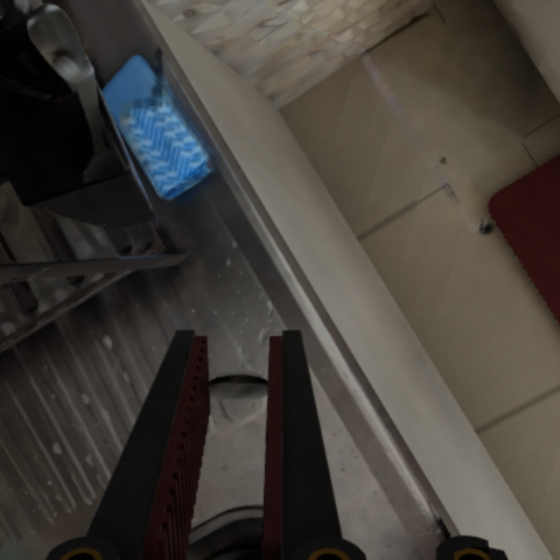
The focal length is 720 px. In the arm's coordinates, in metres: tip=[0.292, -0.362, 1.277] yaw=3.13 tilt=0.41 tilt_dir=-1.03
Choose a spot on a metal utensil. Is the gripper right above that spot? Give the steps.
Metal utensil: pixel (48, 39)
Where the gripper would land: (423, 259)
Gap right in the picture ≈ -0.098 m
Gap up in the picture ≈ 0.109 m
Picture right, in the arm's axes = (cos(yaw), sin(yaw)) = (cos(3.13), sin(3.13)) = (-1.000, 0.012)
Picture up, in the arm's axes = (-sin(yaw), cos(yaw)) = (-0.012, -1.000)
Move = gap right × picture right + gap up × picture up = -0.098 × (-1.000, 0.012) + 0.109 × (-0.012, -1.000) = (0.097, -0.110) m
Target = tip + move = (0.292, -0.362) + (0.097, -0.110) = (0.389, -0.472) m
Distance to move = √(0.097² + (-0.110)²) = 0.147 m
Lined up (within 0.02 m)? 0.147 ≥ 0.02, so no
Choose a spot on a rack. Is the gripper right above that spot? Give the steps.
Rack: pixel (0, 81)
Where the gripper would land: (423, 259)
Gap right in the picture ≈ -0.188 m
Gap up in the picture ≈ 0.120 m
Picture right, in the arm's axes = (cos(yaw), sin(yaw)) = (cos(3.13), sin(3.13)) = (-1.000, 0.012)
Picture up, in the arm's axes = (-sin(yaw), cos(yaw)) = (-0.012, -1.000)
Move = gap right × picture right + gap up × picture up = -0.188 × (-1.000, 0.012) + 0.120 × (-0.012, -1.000) = (0.187, -0.122) m
Target = tip + move = (0.292, -0.362) + (0.187, -0.122) = (0.479, -0.484) m
Distance to move = √(0.187² + (-0.122)²) = 0.223 m
Lined up (within 0.02 m)? 0.223 ≥ 0.02, so no
